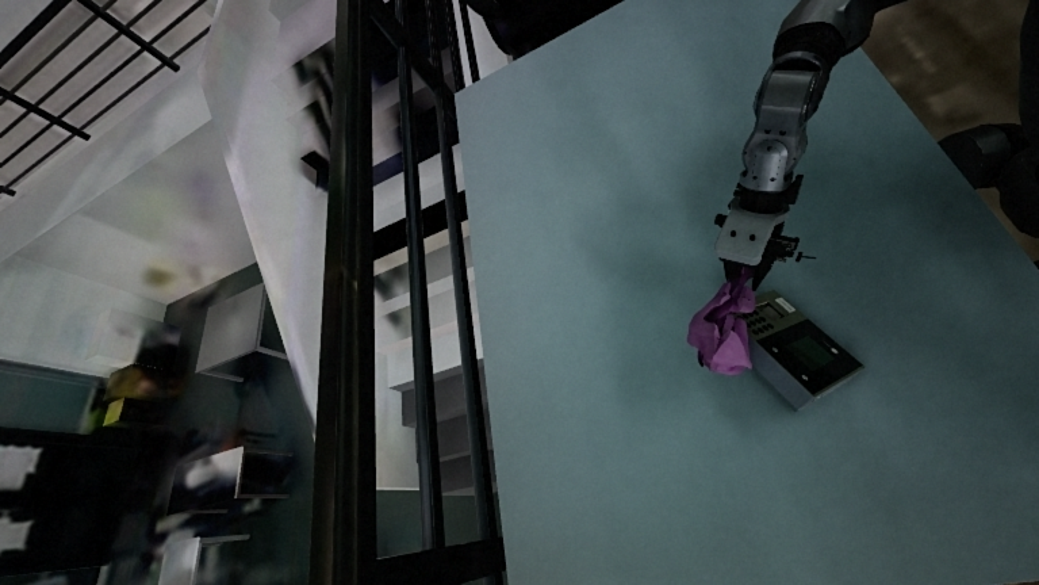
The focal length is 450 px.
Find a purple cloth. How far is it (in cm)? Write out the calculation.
Pixel: (706, 328)
Opposite edges: (718, 372), (724, 283)
Size in pixels = sqrt((724 - 718)^2 + (372 - 283)^2) = 89 px
Actual size ≈ 11.1 cm
Depth = focal length * actual size / size in pixels = 450 * 11.1 / 89 = 56.1 cm
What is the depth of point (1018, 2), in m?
1.402
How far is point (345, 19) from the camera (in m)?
1.101
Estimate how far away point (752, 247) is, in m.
0.489
